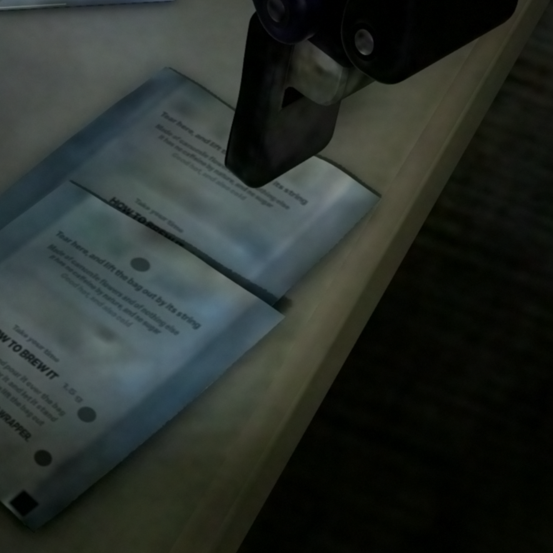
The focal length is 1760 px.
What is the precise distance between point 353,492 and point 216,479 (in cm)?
55.5

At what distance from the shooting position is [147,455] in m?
0.370

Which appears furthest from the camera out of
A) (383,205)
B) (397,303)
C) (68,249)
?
(397,303)

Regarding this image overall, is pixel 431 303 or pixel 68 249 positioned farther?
pixel 431 303

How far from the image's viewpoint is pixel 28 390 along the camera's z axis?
1.214ft

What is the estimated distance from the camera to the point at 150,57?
454 mm

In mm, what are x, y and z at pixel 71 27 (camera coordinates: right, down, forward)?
(-53, -65, 458)

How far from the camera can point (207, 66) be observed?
0.455 meters

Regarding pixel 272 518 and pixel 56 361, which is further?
pixel 272 518

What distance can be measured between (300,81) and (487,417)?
0.691m

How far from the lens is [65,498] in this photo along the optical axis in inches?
13.95

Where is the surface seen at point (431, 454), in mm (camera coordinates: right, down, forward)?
(83, 95, 940)

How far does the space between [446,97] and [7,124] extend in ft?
0.376

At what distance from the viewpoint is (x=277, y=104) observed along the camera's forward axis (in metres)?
0.296

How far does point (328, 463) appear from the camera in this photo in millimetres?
927

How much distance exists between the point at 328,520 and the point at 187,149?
50.4 cm

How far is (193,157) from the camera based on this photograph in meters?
0.424
